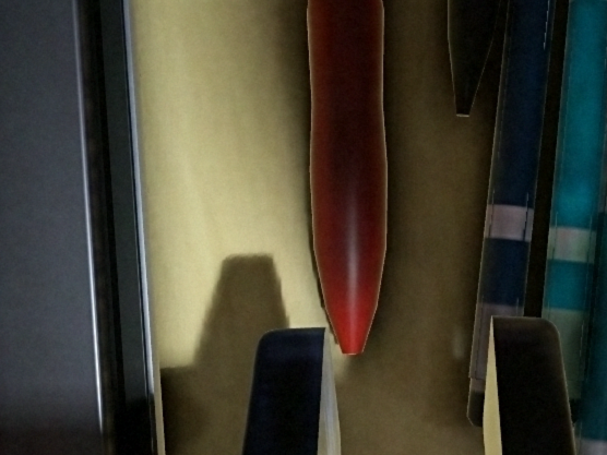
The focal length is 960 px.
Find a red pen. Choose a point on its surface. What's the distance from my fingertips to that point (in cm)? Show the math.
Where the fingertips would meet: pixel (412, 378), depth ≈ 10.6 cm
Red pen: pixel (362, 159), depth ≈ 13.8 cm
Ahead = object depth - fingertip depth = 13.8 - 10.6 = 3.2 cm
Right of the fingertips ≈ -0.7 cm
Down from the fingertips ≈ -2.8 cm
Total distance = √(ahead² + right² + down²) = √(3.2² + (-0.7)² + (-2.8)²) = 4.3 cm
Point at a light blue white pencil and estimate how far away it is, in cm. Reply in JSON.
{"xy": [580, 258], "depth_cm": 14.2}
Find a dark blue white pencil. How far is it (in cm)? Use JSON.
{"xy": [500, 238], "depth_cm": 14.2}
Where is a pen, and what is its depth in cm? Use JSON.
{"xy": [472, 43], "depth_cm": 14.2}
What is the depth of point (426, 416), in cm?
14.8
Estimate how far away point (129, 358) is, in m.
0.133
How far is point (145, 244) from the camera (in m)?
0.136
